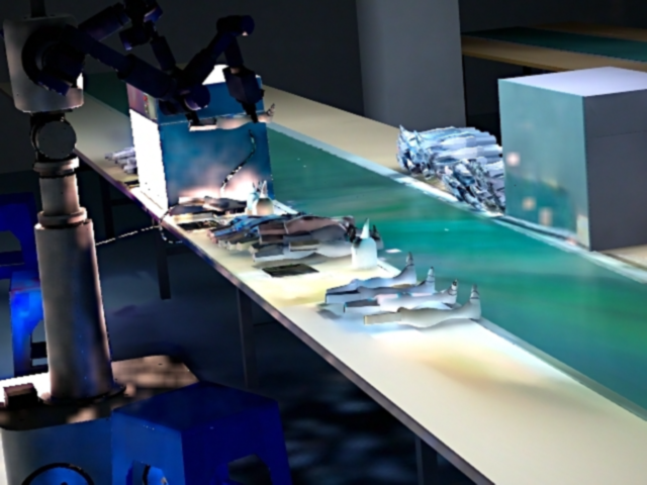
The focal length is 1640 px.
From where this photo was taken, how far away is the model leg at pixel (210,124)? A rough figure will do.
~4.7 m
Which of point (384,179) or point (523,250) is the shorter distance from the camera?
Point (523,250)
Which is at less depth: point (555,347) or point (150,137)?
Point (555,347)
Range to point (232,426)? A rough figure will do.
~4.0 m
